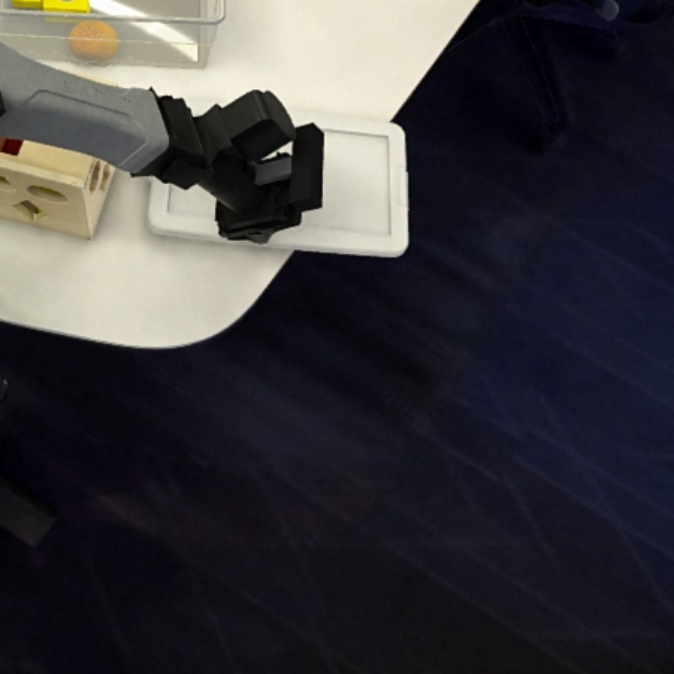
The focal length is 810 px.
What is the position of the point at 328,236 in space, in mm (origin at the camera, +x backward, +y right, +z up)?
(-1016, -12, 127)

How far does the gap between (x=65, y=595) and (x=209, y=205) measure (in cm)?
91.4

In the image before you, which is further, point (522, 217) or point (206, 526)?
point (522, 217)

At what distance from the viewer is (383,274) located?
188.4cm

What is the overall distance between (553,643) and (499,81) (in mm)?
1336

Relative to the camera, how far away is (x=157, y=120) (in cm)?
71.1

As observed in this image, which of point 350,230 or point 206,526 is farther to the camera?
point 206,526

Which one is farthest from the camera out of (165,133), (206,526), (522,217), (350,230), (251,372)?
(522,217)

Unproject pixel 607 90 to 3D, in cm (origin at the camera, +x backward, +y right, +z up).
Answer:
(-218.8, 72.3, 66.4)

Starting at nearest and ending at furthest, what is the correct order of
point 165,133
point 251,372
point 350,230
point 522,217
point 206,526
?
point 165,133
point 350,230
point 206,526
point 251,372
point 522,217

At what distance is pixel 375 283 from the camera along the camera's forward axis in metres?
1.873

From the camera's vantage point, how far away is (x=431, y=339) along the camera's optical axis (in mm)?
1859

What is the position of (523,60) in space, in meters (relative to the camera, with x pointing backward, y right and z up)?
(-2.009, 0.464, 0.690)

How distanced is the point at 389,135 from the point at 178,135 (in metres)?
0.424

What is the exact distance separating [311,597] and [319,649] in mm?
92

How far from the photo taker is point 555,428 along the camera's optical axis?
1.856m

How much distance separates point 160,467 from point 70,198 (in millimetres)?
881

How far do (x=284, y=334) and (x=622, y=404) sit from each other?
30.57 inches

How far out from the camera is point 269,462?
1.700m

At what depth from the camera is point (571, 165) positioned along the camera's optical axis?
2087 millimetres

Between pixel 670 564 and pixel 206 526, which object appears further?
pixel 670 564

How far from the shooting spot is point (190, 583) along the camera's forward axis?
5.247 ft

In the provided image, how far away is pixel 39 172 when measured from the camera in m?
0.841
